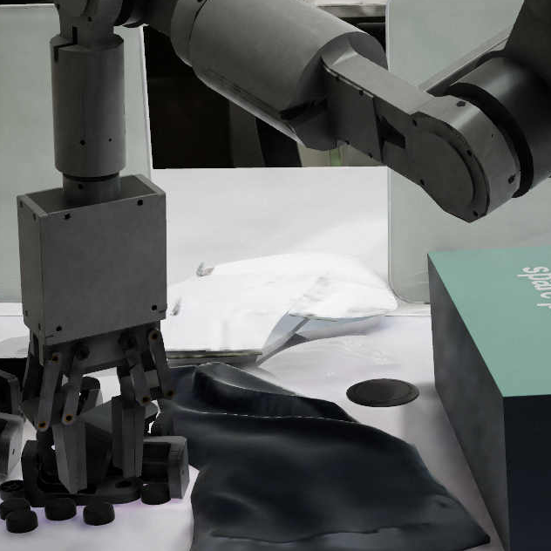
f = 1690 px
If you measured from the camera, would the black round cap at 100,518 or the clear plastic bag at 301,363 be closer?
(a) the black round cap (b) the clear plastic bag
(a) the black round cap
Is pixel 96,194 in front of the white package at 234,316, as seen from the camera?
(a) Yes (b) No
(a) Yes
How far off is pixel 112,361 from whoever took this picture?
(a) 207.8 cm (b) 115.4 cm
(b) 115.4 cm
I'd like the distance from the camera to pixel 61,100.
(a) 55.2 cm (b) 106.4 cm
(b) 106.4 cm
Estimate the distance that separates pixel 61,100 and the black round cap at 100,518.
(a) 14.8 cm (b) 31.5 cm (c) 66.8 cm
(b) 31.5 cm
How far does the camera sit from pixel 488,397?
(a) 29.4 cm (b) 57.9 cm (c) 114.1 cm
(c) 114.1 cm
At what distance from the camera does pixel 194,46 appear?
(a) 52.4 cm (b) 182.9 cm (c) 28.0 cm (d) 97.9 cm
(d) 97.9 cm
